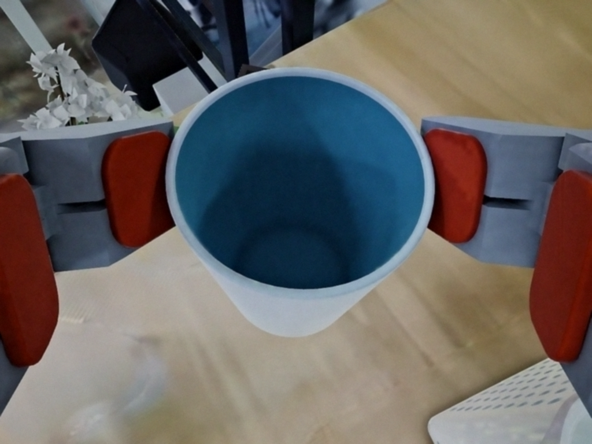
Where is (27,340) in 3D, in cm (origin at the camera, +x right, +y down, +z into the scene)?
(-4.3, 1.9, 6.4)

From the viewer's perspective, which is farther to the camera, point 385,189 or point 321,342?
point 321,342

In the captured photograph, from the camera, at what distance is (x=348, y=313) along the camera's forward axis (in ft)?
1.255

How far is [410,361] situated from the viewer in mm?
365

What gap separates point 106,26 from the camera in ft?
4.119

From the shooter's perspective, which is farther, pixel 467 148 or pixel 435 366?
pixel 435 366

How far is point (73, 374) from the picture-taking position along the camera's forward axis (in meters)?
0.357

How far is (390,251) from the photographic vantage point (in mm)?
137

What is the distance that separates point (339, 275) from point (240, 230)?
0.196ft

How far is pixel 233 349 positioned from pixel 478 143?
316 mm

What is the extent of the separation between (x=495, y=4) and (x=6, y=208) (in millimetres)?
667

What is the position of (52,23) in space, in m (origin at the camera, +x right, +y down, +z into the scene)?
(-0.957, -0.780, 1.566)

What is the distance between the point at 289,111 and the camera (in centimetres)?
15.0

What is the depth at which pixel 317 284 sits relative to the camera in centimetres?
21.7

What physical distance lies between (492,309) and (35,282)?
1.315 ft

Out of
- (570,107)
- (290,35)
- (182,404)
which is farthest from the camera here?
(290,35)

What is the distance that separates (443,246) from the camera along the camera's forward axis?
411 mm
